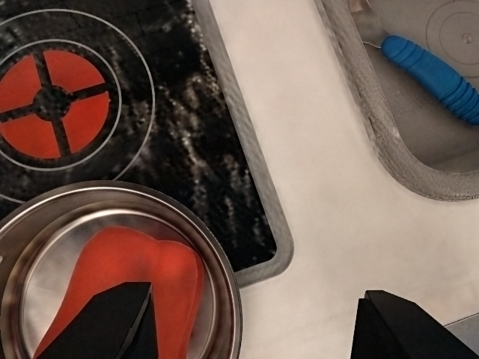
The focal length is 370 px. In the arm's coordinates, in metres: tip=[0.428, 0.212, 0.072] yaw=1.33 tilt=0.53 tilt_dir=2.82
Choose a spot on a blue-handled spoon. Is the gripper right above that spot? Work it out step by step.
Blue-handled spoon: pixel (400, 54)
Where the gripper would land: (242, 282)
Error right in the picture ≈ 0.105 m
Error up in the picture ≈ 0.135 m
Picture right, in the arm's axes = (cos(yaw), sin(yaw)) = (cos(1.33), sin(1.33)) = (0.238, 0.971)
Picture up, in the arm's axes = (-sin(yaw), cos(yaw)) = (-0.971, 0.238)
Move = error right × picture right + error up × picture up = 0.105 × (0.238, 0.971) + 0.135 × (-0.971, 0.238) = (-0.106, 0.134) m
Goal = tip + move = (0.428, 0.212) + (-0.106, 0.134) = (0.322, 0.346) m
Length of the move = √((-0.106)² + 0.134²) = 0.171 m
Lined up (within 0.02 m)? 0.171 ≥ 0.02, so no
